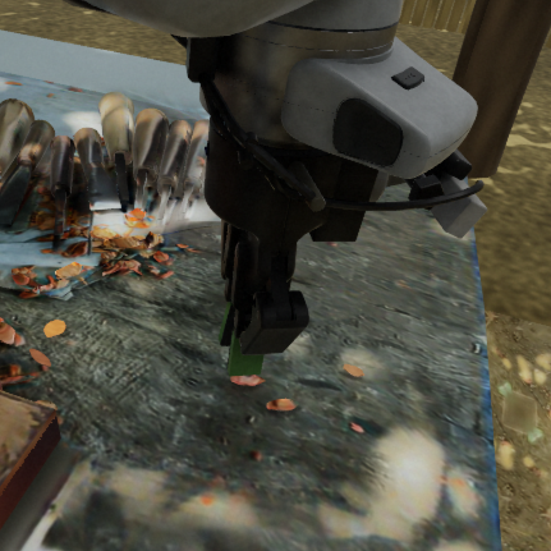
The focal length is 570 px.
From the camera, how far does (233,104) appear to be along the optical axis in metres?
0.27

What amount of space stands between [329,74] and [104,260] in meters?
0.38

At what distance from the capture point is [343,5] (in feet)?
0.79

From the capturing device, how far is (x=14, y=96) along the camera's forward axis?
33.33 inches

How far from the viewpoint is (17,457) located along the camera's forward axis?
0.33 m

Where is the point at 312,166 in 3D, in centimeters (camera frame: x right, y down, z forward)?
(1.7, -5.2, 28.9)

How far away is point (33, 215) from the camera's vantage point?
1.992 ft

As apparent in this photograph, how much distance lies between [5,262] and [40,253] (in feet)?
0.11

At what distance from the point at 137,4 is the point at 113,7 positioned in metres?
0.02

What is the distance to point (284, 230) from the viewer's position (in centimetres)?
30.6

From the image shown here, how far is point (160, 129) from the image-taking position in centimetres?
73.4

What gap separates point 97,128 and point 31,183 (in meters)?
0.17

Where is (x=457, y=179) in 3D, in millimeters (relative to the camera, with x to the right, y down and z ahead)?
(99, -51, 338)

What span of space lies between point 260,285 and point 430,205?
0.324 feet

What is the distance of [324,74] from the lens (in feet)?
0.81

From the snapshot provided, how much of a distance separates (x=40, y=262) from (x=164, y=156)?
22.3 centimetres

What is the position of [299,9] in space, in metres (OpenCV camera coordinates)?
(0.008, -0.103, 0.239)

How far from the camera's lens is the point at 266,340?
32.6 centimetres
